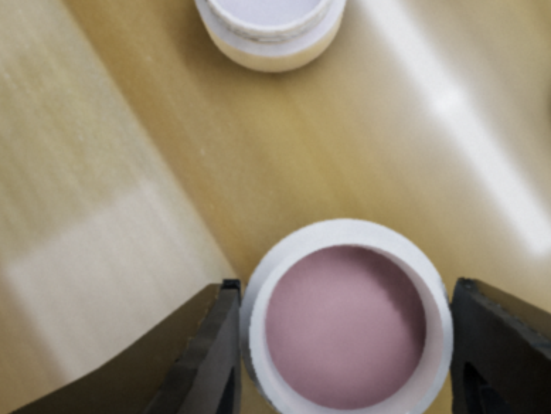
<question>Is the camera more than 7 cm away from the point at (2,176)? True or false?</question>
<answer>true</answer>
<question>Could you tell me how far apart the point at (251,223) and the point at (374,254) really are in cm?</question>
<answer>5.1</answer>
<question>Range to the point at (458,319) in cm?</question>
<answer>8.7</answer>
